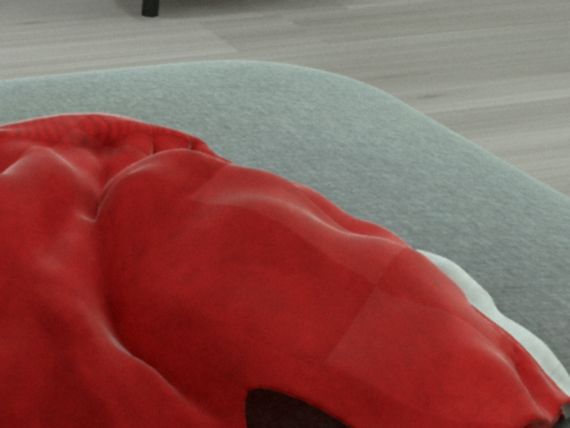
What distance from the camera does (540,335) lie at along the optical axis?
614mm

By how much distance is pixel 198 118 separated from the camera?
887mm

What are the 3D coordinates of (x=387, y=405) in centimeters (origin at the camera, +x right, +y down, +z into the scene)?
(3.2, 5.9, 50.3)

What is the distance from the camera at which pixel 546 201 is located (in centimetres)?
82.9

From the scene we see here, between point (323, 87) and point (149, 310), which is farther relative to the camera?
point (323, 87)

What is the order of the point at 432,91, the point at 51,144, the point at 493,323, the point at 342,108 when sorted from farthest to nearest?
the point at 432,91 → the point at 342,108 → the point at 51,144 → the point at 493,323

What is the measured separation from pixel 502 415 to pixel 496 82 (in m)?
1.781

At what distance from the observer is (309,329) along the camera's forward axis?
53.2 cm

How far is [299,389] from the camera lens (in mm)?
502

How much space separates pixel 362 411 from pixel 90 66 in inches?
72.24

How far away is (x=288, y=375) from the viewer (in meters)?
0.506

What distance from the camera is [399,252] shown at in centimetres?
59.3

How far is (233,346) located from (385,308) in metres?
0.064

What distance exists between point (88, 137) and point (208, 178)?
75mm

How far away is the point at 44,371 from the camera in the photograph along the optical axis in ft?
1.681

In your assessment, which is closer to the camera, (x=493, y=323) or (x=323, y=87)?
(x=493, y=323)

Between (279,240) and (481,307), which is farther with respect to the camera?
(481,307)

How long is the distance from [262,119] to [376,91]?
0.585 ft

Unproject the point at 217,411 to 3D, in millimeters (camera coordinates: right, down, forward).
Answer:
(-21, 62, 506)

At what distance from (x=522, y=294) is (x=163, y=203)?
0.166 metres

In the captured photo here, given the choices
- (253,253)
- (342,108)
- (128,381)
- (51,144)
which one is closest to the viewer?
(128,381)

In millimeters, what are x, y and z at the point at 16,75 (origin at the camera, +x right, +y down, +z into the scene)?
(-371, -191, 2243)

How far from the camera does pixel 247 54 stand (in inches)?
92.83
